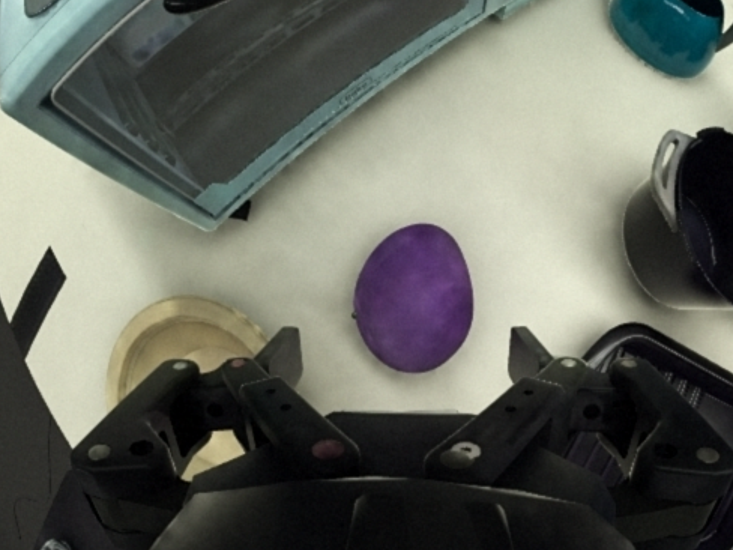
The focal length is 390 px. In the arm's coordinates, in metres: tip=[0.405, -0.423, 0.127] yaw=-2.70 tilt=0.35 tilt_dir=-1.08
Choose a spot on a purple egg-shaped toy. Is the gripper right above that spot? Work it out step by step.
Purple egg-shaped toy: pixel (398, 310)
Where the gripper would land: (406, 338)
Error right in the image ~ -0.003 m
Error up in the image ~ 0.014 m
Image right, in the arm's axes = (cos(yaw), sin(yaw)) = (cos(-2.70), sin(-2.70)) = (-0.904, -0.427)
Image up, in the arm's axes = (-sin(yaw), cos(yaw)) = (0.427, -0.904)
Move = error right * image right + error up * image up = -0.003 * (-0.904, -0.427) + 0.014 * (0.427, -0.904) = (0.009, -0.011) m
New position = tip + move = (0.405, -0.423) + (0.009, -0.011) = (0.414, -0.434) m
Length of the move = sqrt(0.009**2 + (-0.011)**2) = 0.014 m
Lined up (within 0.02 m)? 0.014 < 0.02, so yes
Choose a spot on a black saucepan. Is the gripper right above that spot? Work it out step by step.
Black saucepan: pixel (702, 215)
Where the gripper would land: (406, 338)
Error right in the image ~ 0.246 m
Error up in the image ~ 0.084 m
Image right, in the arm's axes = (cos(yaw), sin(yaw)) = (cos(-2.70), sin(-2.70)) = (-0.904, -0.427)
Image up, in the arm's axes = (-sin(yaw), cos(yaw)) = (0.427, -0.904)
Move = error right * image right + error up * image up = 0.246 * (-0.904, -0.427) + 0.084 * (0.427, -0.904) = (-0.187, -0.181) m
New position = tip + move = (0.405, -0.423) + (-0.187, -0.181) = (0.218, -0.604) m
Length of the move = sqrt((-0.187)**2 + (-0.181)**2) = 0.260 m
Lined up (within 0.02 m)? 0.260 >= 0.02, so no
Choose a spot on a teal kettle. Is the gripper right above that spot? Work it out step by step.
Teal kettle: pixel (669, 3)
Where the gripper would land: (406, 338)
Error right in the image ~ 0.227 m
Error up in the image ~ 0.260 m
Image right, in the arm's axes = (cos(yaw), sin(yaw)) = (cos(-2.70), sin(-2.70)) = (-0.904, -0.427)
Image up, in the arm's axes = (-sin(yaw), cos(yaw)) = (0.427, -0.904)
Move = error right * image right + error up * image up = 0.227 * (-0.904, -0.427) + 0.260 * (0.427, -0.904) = (-0.094, -0.332) m
New position = tip + move = (0.405, -0.423) + (-0.094, -0.332) = (0.311, -0.755) m
Length of the move = sqrt((-0.094)**2 + (-0.332)**2) = 0.345 m
Lined up (within 0.02 m)? 0.345 >= 0.02, so no
